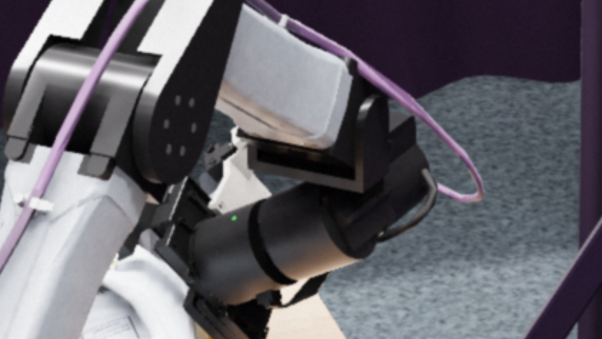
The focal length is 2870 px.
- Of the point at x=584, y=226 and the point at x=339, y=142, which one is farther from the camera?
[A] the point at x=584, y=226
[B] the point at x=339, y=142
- A
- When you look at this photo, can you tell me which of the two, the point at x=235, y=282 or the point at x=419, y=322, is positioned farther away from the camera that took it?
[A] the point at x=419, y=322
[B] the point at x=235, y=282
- A
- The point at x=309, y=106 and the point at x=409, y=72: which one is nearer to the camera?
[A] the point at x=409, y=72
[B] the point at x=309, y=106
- B
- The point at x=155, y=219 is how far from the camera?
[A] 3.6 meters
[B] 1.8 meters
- B
